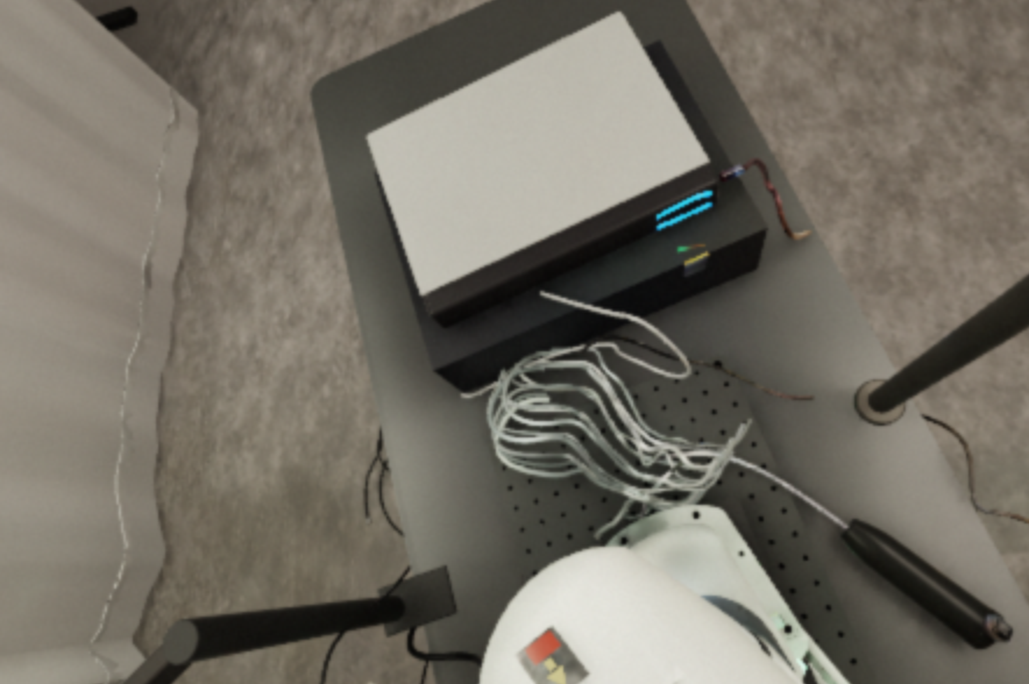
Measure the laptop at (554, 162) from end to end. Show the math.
Real size ≈ 33.9 cm
Edge pixels: (400, 238), (675, 103)
Size in the image = √((675 − 400)² + (238 − 103)²) = 306 px
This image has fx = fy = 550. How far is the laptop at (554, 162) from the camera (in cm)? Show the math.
Distance = focal length × real size ÷ size in the image = 550 × 33.9 ÷ 306 = 60.9 cm
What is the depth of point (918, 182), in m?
1.56
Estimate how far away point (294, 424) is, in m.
1.76
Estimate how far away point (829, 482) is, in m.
0.60
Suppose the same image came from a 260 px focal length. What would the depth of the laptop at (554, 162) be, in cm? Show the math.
Distance = focal length × real size ÷ size in the image = 260 × 33.9 ÷ 306 = 28.8 cm
